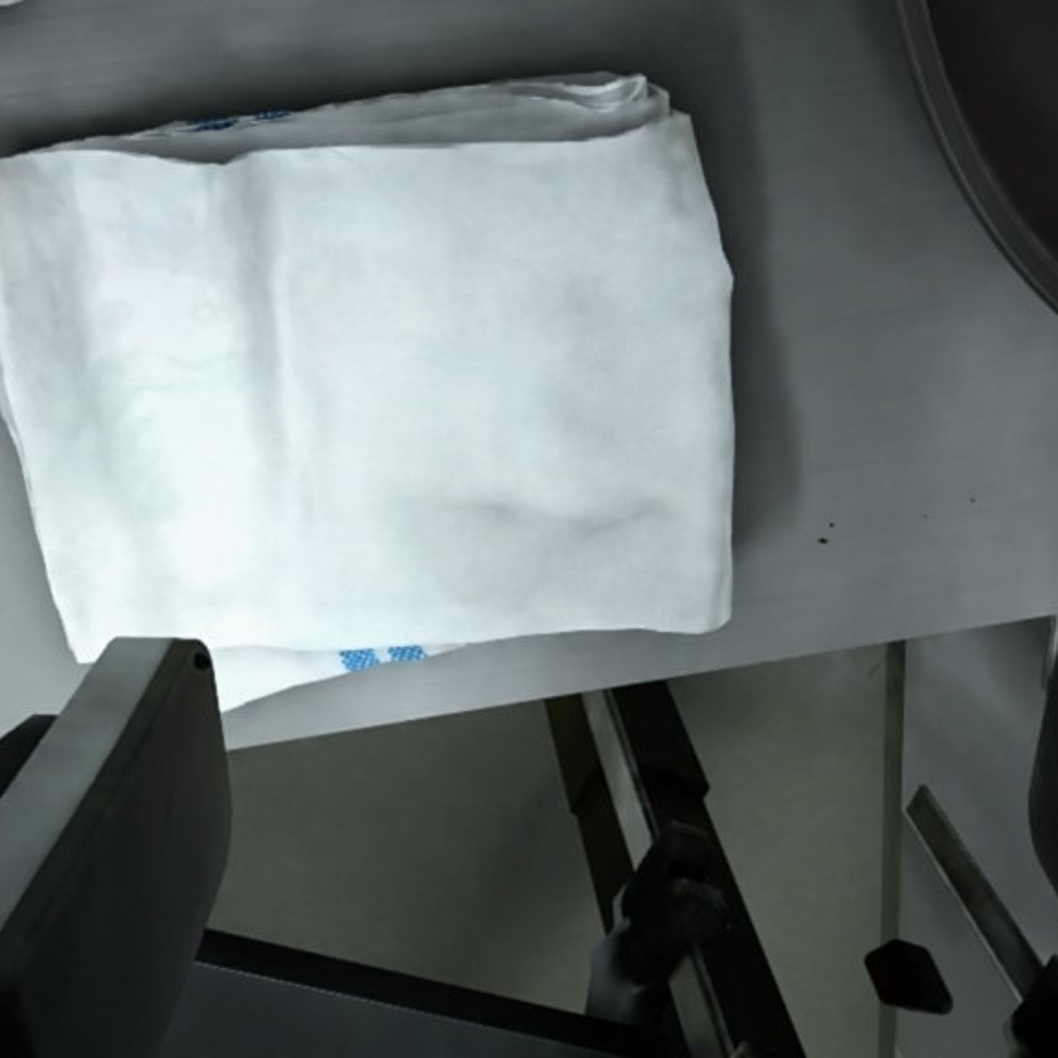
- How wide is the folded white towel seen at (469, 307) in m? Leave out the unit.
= 0.184
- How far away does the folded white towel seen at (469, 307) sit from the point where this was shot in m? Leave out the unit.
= 0.292
